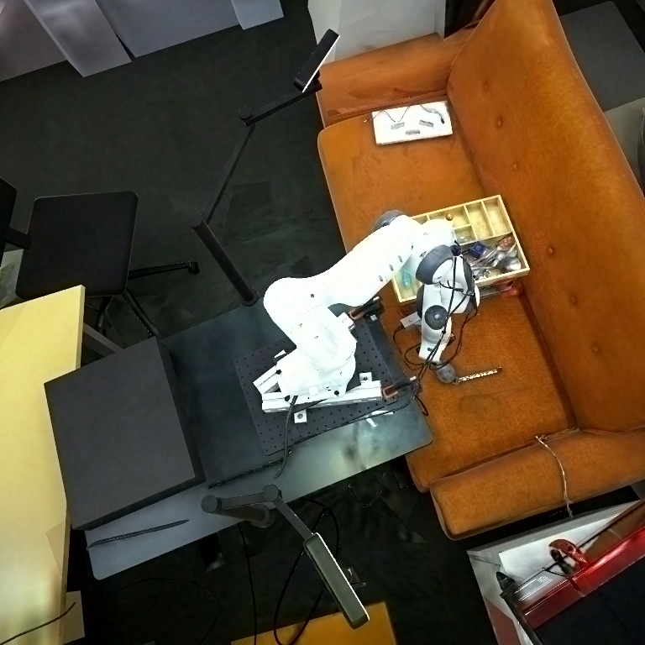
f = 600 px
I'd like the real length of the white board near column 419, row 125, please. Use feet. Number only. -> 1.0
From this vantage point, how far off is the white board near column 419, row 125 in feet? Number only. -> 7.9
